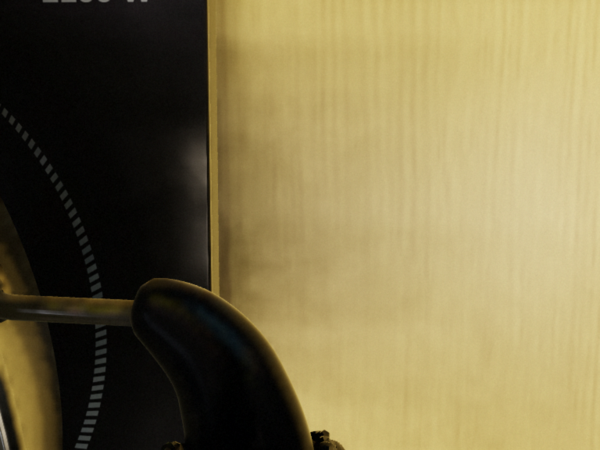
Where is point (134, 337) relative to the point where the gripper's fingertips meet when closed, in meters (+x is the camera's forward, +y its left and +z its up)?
(0.094, 0.046, 0.003)

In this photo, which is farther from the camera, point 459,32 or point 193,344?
point 459,32

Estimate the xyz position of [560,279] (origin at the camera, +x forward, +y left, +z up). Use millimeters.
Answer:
(230, -104, -22)

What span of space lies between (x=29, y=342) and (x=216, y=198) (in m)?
0.096

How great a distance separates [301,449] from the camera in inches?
3.06

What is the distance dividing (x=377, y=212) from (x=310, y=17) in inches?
3.15

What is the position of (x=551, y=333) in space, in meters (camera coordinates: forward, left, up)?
(0.233, -0.102, -0.044)

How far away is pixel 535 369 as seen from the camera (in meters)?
0.236

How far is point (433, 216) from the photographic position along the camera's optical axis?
229 mm

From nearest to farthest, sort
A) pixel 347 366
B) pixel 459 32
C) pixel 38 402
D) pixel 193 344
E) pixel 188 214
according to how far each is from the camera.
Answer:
1. pixel 193 344
2. pixel 38 402
3. pixel 188 214
4. pixel 459 32
5. pixel 347 366

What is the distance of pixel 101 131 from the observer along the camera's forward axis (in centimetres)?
17.9

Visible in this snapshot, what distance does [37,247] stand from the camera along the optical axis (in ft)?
0.607

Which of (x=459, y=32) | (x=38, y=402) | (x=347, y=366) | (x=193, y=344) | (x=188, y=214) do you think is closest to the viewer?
(x=193, y=344)

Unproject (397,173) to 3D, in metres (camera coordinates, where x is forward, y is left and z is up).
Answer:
(0.228, -0.038, 0.021)

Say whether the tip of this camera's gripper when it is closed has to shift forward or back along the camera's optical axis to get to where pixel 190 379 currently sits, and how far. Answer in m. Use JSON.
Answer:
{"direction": "back", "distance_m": 0.017}

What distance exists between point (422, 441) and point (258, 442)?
0.615 ft

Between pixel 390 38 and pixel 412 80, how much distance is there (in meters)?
0.018

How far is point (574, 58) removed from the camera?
8.59 inches

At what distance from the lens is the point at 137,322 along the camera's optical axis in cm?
7.7

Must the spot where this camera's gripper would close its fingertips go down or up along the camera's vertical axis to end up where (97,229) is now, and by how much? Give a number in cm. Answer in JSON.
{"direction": "up", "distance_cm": 3.9}

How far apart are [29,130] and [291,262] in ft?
0.354

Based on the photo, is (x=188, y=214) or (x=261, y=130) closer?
(x=188, y=214)

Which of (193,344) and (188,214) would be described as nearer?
(193,344)

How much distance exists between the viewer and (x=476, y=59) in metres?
0.220

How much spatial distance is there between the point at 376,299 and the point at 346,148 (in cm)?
6.2

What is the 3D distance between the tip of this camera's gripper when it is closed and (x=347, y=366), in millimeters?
150

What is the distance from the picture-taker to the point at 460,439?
0.792 ft
